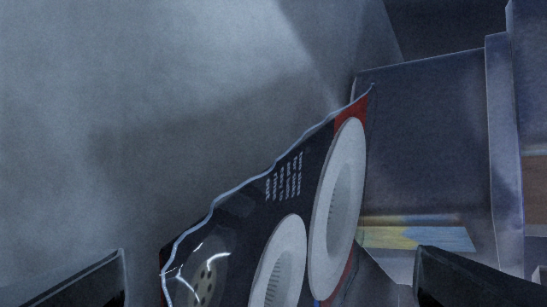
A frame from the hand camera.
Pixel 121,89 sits 187 mm from the camera.
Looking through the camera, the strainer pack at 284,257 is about 227 mm away.
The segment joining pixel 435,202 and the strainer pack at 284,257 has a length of 166 mm.
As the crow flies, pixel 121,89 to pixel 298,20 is 186 mm.
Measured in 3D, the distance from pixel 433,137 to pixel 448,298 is 289 mm.
